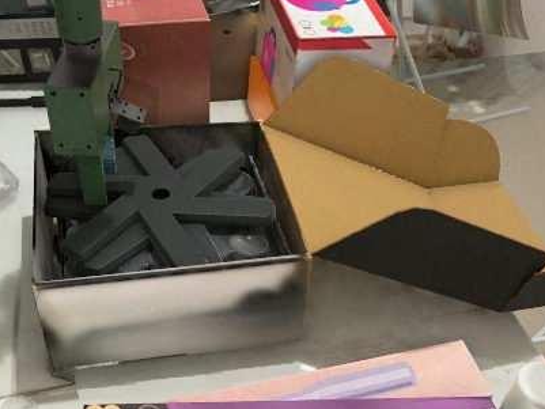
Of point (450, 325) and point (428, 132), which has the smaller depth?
point (450, 325)
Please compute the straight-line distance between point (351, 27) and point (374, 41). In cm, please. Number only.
3.5
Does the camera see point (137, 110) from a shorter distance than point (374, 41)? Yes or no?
yes
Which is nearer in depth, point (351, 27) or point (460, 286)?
point (460, 286)
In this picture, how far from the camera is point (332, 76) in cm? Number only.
95.5
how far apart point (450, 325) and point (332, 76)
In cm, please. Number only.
34.0
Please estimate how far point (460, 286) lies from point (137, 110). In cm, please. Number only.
40.0
